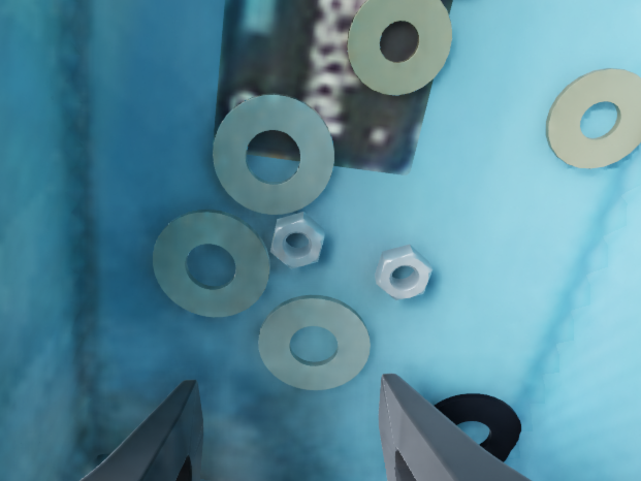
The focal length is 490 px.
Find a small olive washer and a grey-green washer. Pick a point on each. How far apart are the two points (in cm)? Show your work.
Small olive washer: pixel (436, 36), depth: about 8.4 cm
Grey-green washer: pixel (291, 197), depth: about 9.8 cm
Difference in the image plane: about 3.5 cm
Depth difference = 9.8 - 8.4 = 1.4 cm
Straight-line distance = sqrt(difference in the image plane^2 + depth difference^2) = sqrt(3.5^2 + 1.4^2) = 3.8 cm
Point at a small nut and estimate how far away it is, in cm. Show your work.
Pixel: (390, 257)
Edges: (375, 279), (430, 265)
Size in pixels = sqrt((430 - 375)^2 + (279 - 265)^2) = 57 px
Physical size: about 1.1 cm
Depth = focal length * physical size / size in pixels = 490 * 1.1 / 57 = 9.5 cm
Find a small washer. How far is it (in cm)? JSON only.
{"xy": [564, 111], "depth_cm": 8.7}
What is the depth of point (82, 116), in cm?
9.6
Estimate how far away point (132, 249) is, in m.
0.108
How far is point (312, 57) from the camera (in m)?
0.088
